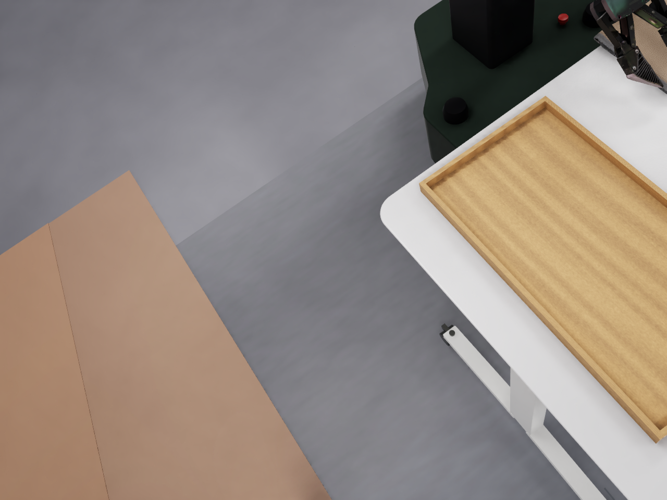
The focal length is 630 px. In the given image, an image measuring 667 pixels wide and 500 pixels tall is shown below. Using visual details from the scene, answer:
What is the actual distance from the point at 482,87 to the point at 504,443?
0.928 metres

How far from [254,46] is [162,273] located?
978 mm

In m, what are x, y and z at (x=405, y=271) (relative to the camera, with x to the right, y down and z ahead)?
(0.210, 0.063, 1.862)

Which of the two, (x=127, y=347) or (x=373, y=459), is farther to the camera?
(x=127, y=347)

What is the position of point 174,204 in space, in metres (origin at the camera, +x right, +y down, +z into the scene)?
(-0.543, -0.156, 2.172)

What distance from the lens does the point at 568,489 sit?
1505 mm

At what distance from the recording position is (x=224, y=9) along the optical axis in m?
2.583

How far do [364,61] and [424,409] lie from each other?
1.262 m

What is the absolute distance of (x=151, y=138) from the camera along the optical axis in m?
2.339

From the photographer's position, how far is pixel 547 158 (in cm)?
101.7

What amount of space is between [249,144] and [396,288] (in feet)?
2.542

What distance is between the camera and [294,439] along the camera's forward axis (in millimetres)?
1702

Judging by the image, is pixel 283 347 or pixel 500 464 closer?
pixel 500 464

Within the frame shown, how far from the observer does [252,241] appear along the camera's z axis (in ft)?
6.659

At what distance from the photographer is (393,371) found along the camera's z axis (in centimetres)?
173.1

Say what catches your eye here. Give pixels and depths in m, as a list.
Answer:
- wooden tray [538,105]: 1.048 m

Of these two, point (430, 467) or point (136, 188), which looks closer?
point (430, 467)

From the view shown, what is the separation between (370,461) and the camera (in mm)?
1636
